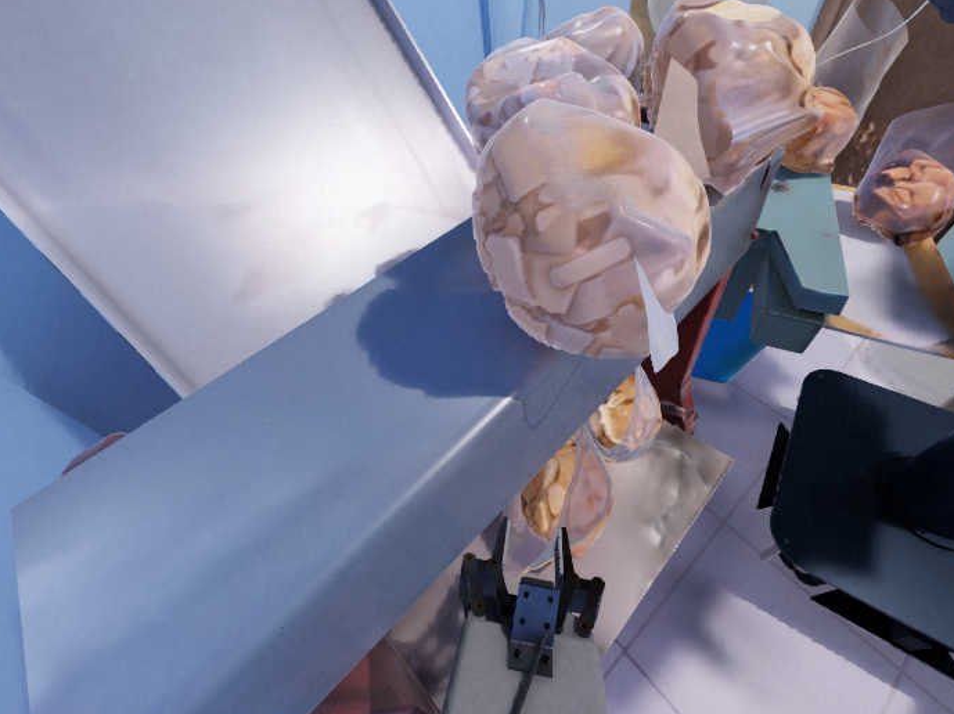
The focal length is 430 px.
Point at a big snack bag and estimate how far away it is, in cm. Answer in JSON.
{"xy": [737, 49], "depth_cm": 25.0}
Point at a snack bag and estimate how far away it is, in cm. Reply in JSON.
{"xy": [914, 194], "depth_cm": 60.2}
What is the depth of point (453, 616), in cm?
51.8
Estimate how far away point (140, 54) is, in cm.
44.5
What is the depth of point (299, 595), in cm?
17.4
